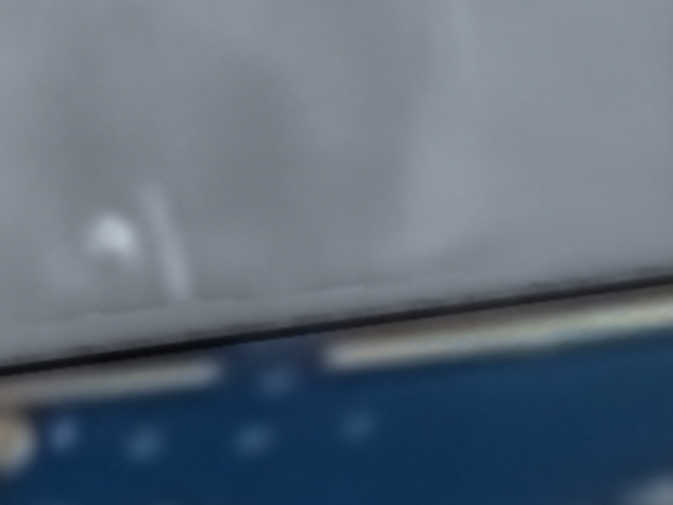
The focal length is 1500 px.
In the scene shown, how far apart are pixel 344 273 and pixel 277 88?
2.5cm

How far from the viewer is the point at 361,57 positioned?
0.17 metres

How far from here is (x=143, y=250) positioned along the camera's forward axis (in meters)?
0.18

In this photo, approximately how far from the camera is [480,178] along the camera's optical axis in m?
0.17

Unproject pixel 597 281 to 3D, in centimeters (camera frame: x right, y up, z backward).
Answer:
(3.1, -0.4, -17.9)

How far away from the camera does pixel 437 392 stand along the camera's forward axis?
18.5cm

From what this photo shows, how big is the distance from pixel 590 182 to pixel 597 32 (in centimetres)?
1.8

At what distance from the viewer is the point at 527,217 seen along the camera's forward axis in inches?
6.94

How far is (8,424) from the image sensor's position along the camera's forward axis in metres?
0.19

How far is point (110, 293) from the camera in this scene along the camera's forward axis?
18.7cm

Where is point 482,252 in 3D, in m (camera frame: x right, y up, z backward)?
(0.017, 0.000, -0.179)

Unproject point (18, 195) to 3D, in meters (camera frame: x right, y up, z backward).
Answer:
(-0.037, 0.007, -0.182)

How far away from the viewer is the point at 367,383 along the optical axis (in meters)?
0.19

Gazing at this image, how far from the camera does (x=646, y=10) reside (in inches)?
6.43
